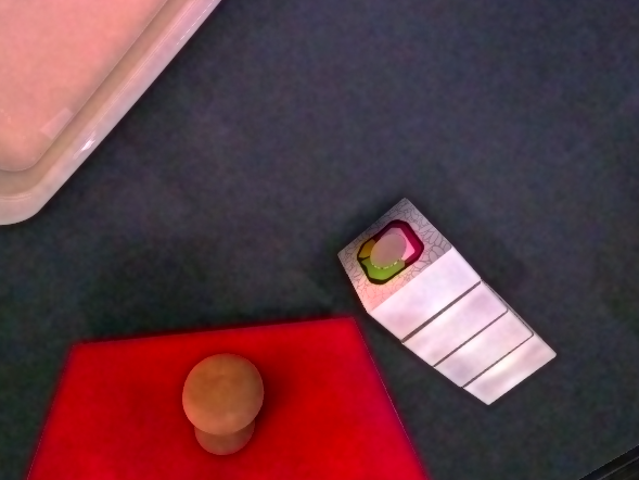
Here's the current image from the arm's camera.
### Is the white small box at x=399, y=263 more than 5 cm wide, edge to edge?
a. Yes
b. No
b

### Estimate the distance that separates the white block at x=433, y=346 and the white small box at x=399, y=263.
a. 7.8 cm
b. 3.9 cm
b

